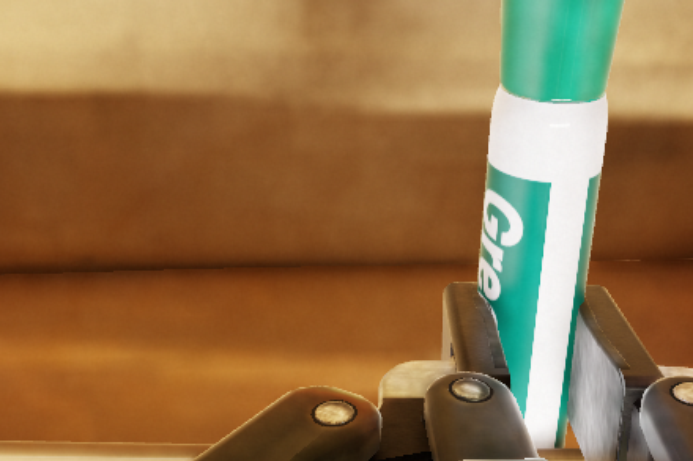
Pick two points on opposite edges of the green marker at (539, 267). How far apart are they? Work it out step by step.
Physical span ≈ 1.7 cm
Endpoints: (478, 261), (587, 272)
Span in pixels = sqrt((587 - 478)^2 + (272 - 261)^2) = 110 px
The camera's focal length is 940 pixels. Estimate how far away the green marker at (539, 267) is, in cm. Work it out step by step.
Depth = focal length * physical span / span in pixels = 940 * 1.7 / 110 = 14.5 cm
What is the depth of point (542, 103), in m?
0.14
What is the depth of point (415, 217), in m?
0.35
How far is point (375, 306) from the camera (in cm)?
35.5
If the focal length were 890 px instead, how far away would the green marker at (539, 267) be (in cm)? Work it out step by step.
Depth = focal length * physical span / span in pixels = 890 * 1.7 / 110 = 13.8 cm
